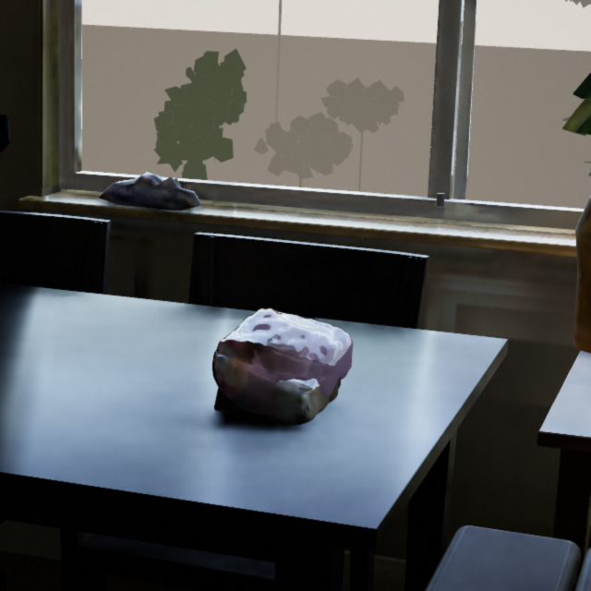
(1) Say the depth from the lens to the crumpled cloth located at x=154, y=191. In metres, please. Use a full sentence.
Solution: The distance from the camera to the crumpled cloth located at x=154, y=191 comes out to 3.06 m.
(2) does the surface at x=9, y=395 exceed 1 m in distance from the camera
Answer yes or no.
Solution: Yes.
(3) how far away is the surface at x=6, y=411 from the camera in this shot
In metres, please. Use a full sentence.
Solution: The distance between the lens and the surface at x=6, y=411 is 1.93 m.
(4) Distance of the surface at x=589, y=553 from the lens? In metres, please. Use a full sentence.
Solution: The picture puts the surface at x=589, y=553 at a depth of 1.74 m.
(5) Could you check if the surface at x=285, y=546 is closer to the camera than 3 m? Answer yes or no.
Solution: Yes.
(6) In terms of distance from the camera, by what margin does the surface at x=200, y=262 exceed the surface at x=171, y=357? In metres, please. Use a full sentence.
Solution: The surface at x=200, y=262 is more remote from the camera than the surface at x=171, y=357 by 0.36 m.
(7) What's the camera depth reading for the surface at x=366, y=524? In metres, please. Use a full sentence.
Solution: The camera depth at the surface at x=366, y=524 is 1.59 m.
